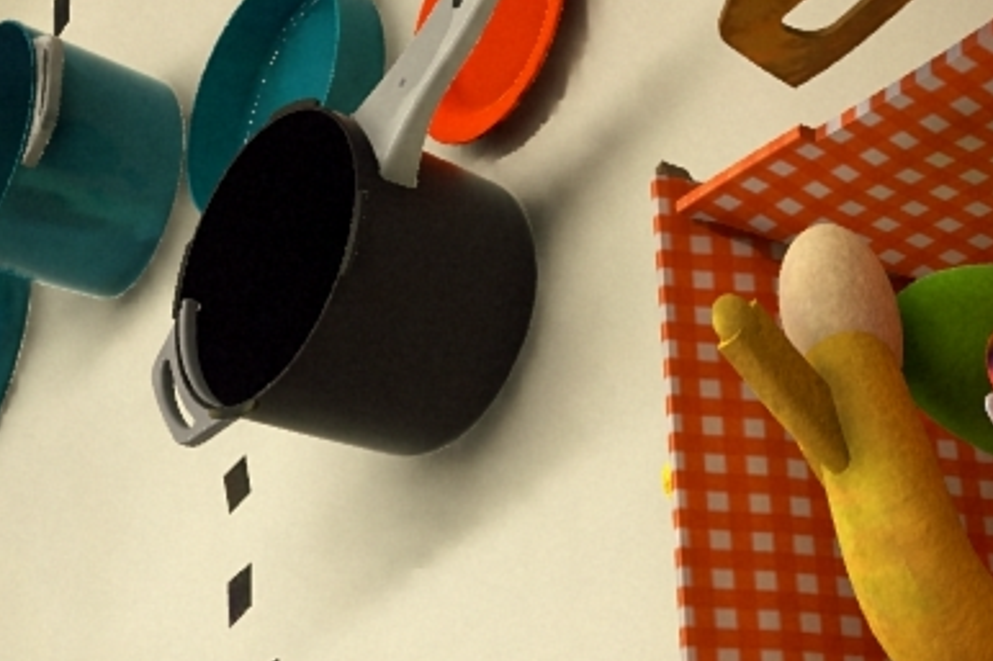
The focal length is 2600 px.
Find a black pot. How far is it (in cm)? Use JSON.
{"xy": [353, 286], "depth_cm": 86.2}
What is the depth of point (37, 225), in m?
1.148
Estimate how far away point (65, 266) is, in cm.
117.0
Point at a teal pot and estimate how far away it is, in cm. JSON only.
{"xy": [9, 135], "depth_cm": 124.0}
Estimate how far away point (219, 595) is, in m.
1.054
